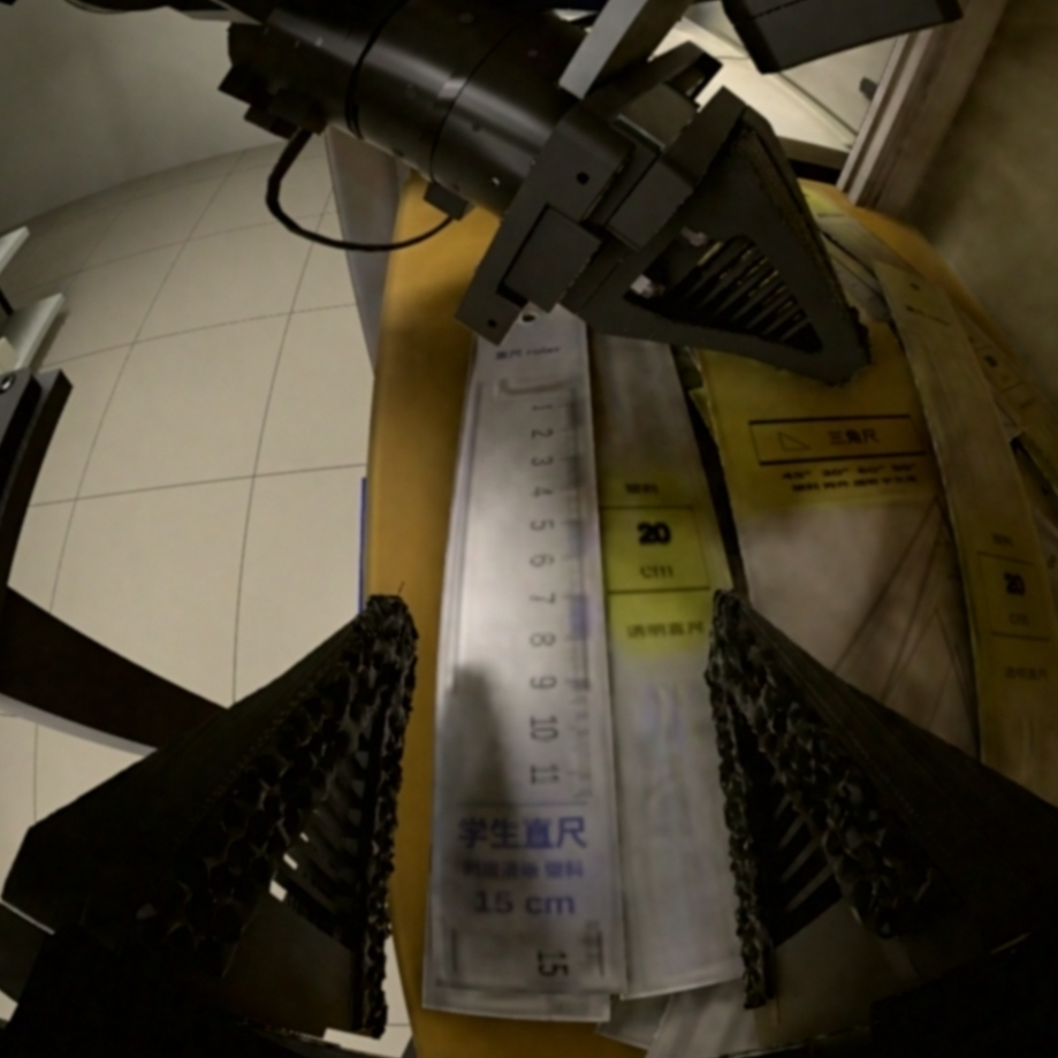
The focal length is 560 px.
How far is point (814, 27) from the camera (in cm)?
6.4
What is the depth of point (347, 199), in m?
0.244
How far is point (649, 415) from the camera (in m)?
0.161
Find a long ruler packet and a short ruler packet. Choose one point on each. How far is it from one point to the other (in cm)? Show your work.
Long ruler packet: pixel (1030, 660), depth ~ 11.1 cm
Short ruler packet: pixel (546, 730), depth ~ 10.7 cm
Difference in the image plane ~ 12.3 cm
Depth difference = 11.1 - 10.7 = 0.4 cm
Straight-line distance = sqrt(difference in the image plane**2 + depth difference**2) = sqrt(12.3**2 + 0.4**2) = 12.3 cm
